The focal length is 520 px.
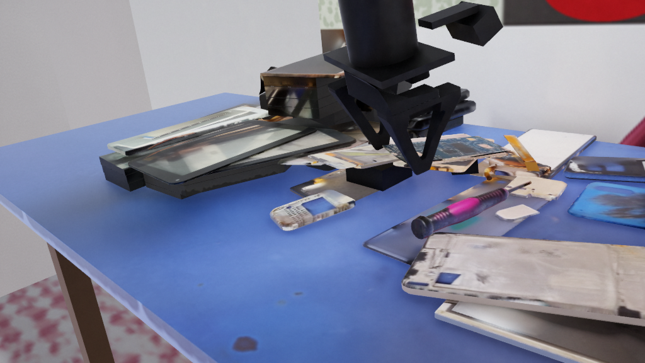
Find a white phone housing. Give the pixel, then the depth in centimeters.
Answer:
[298, 208], 46.1 centimeters

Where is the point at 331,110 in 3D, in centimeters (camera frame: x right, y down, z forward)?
(1.0, -8.5, 62.3)

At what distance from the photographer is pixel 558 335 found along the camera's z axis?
27.7cm

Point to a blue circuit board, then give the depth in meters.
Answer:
[481,149], 0.501 meters

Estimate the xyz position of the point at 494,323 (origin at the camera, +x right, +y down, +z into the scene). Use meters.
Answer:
(0.097, 0.080, 0.292)

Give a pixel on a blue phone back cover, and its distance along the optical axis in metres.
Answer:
(625, 210), 0.411 metres

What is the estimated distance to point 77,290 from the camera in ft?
2.909

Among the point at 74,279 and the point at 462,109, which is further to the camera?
the point at 74,279

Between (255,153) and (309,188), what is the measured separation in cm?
7.0

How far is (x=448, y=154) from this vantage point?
48.2 cm

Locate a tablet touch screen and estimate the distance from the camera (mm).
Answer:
[187,166], 517 mm

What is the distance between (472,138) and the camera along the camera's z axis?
1.744 ft

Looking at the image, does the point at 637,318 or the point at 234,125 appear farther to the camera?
the point at 234,125

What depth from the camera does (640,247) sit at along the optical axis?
0.329 meters

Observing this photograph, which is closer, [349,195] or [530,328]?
[530,328]

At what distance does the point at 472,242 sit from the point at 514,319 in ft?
0.267

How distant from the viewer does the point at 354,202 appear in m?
0.459

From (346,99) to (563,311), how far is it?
25.9 centimetres

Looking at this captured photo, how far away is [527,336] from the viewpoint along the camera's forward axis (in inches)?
10.97

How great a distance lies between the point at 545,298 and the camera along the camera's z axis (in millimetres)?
292
